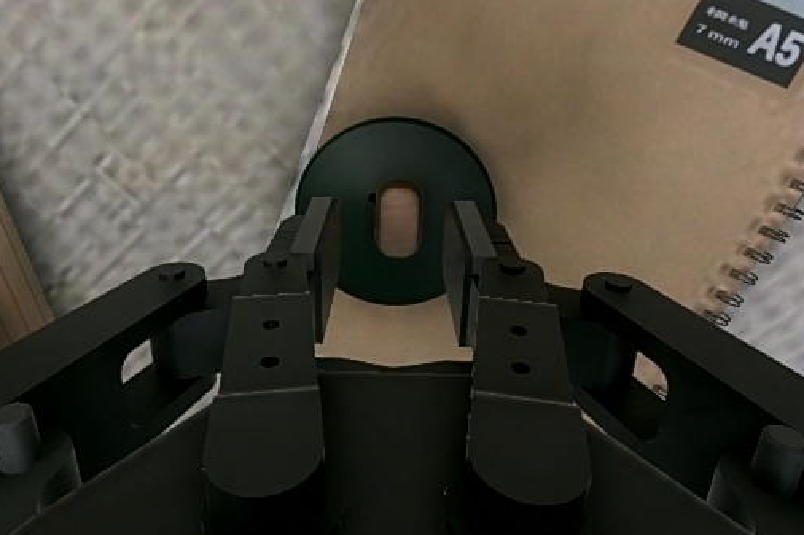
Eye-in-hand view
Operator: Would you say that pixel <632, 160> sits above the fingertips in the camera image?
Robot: Yes.
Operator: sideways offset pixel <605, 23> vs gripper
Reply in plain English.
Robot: My estimate is 2.4 inches right.
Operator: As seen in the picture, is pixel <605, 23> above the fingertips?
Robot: Yes.
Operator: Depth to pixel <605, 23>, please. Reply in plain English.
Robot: Its depth is about 6.6 inches.
